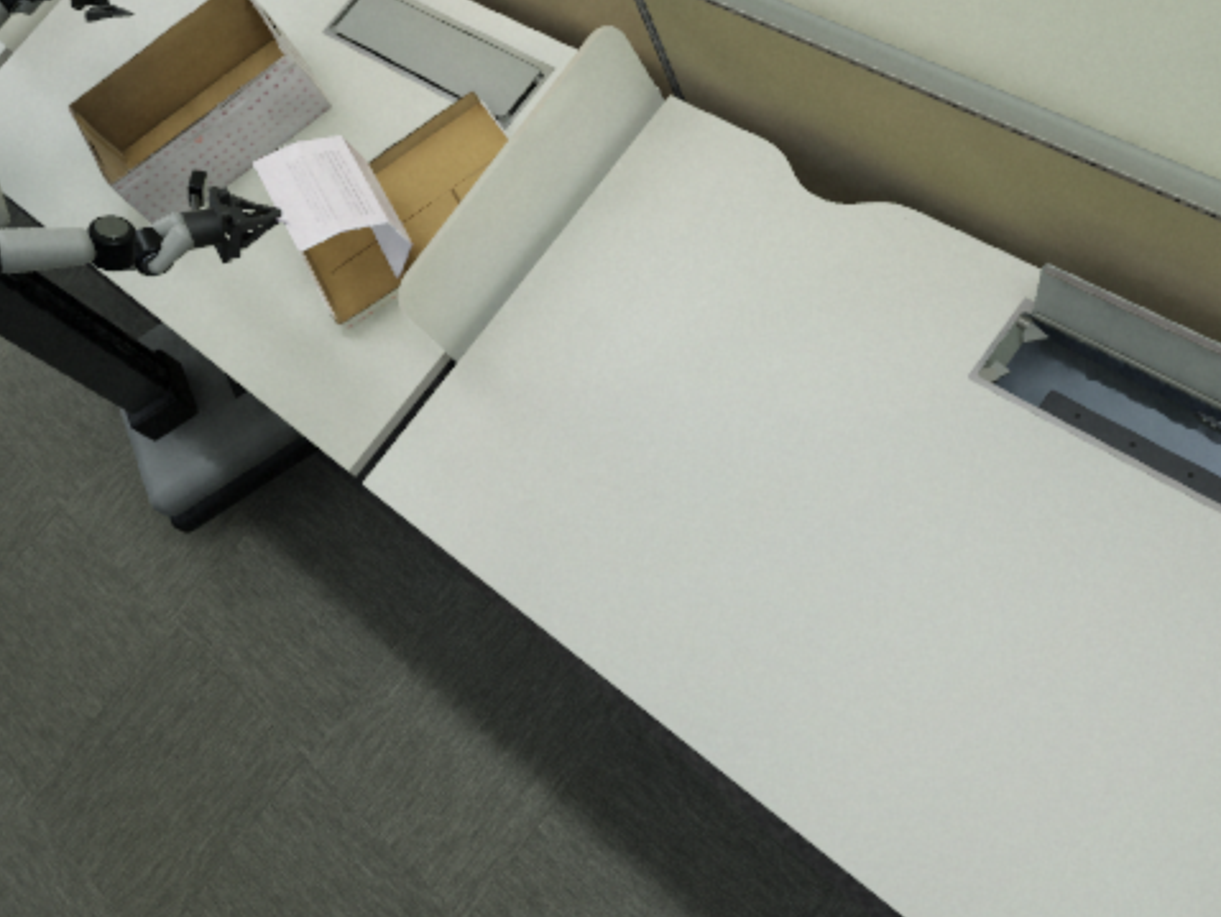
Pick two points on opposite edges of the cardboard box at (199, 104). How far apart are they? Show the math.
Physical size ≈ 41.2 cm
Opposite edges: (102, 178), (288, 39)
Apparent size = √((288 - 102)² + (178 - 39)²) = 232 px
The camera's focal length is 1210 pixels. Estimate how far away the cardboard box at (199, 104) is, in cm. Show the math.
Distance from the camera = focal length × physical size / apparent size = 1210 × 41.2 / 232 = 214.9 cm
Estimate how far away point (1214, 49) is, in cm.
119.5
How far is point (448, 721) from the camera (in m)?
2.476
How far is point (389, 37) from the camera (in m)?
2.218
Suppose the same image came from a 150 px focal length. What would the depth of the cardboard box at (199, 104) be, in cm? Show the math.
Distance from the camera = focal length × physical size / apparent size = 150 × 41.2 / 232 = 26.6 cm
